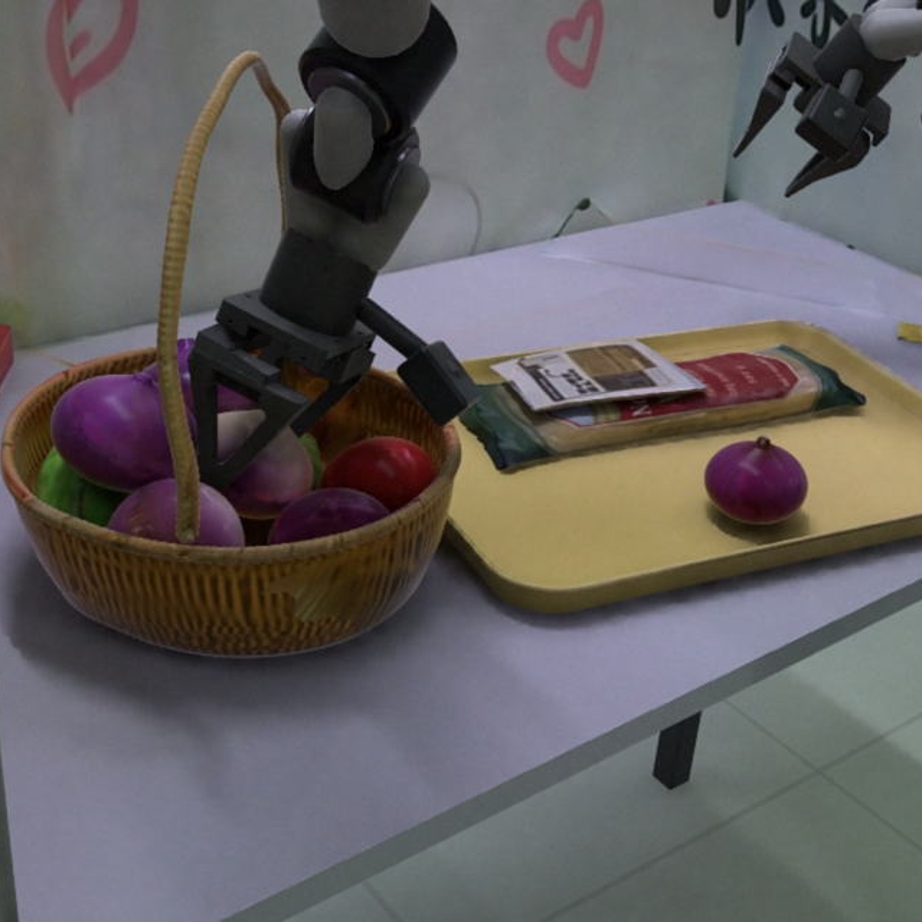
Measure the width of the purple onion at (735, 490) from the image. (Unit: millimeters) Tell me briefly.
Something like 67 mm.

From where this photo was taken, how far away is the purple onion at (735, 490), in millimeters? Tell me briefly.
947 mm or so.

